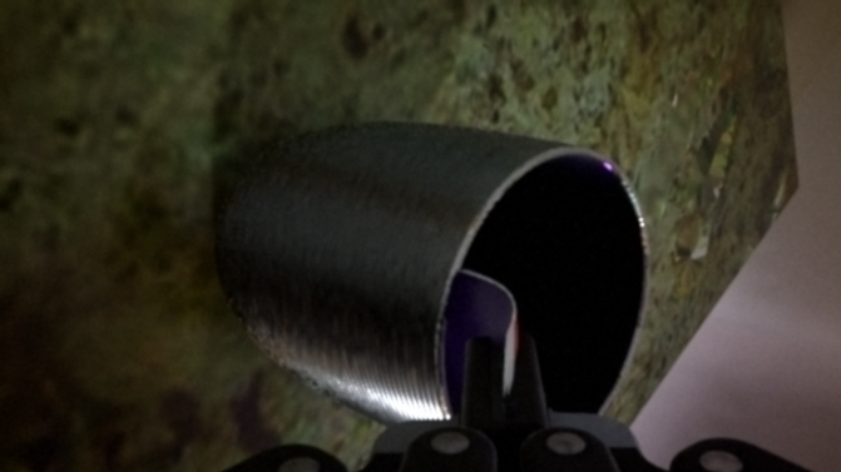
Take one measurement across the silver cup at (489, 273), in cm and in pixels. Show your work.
Physical size ≈ 11.8 cm
Edges: (217, 273), (648, 273)
Size in the image = 648 - 217 = 431 px
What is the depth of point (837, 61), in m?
1.543
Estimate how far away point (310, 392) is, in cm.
26.2
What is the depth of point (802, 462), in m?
1.873
